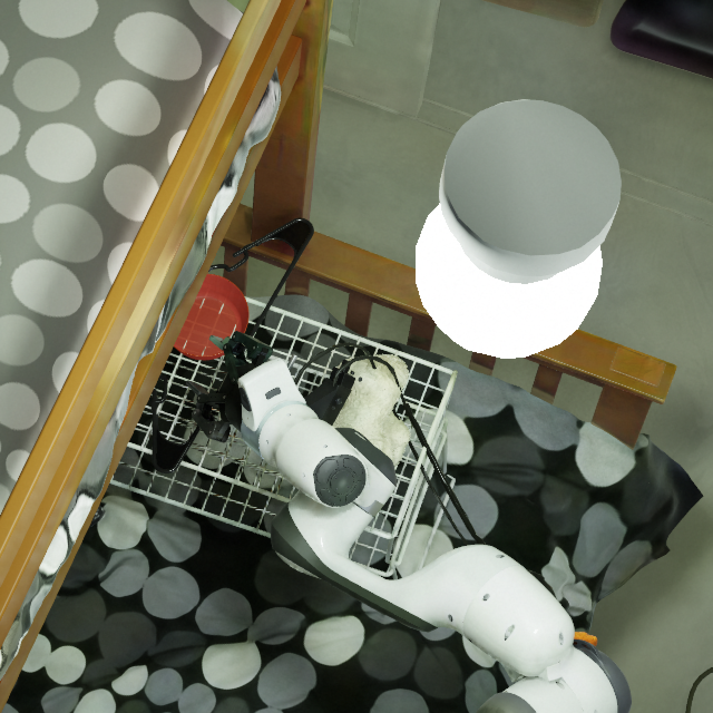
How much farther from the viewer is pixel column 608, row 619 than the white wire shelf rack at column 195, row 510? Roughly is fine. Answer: 1.0 metres.
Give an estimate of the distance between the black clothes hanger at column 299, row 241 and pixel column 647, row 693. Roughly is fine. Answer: 1.4 metres
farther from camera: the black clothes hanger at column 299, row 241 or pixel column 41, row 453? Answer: The black clothes hanger at column 299, row 241, I'd say.
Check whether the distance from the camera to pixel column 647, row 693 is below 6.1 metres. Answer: Yes.
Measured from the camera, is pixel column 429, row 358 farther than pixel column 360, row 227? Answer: No.
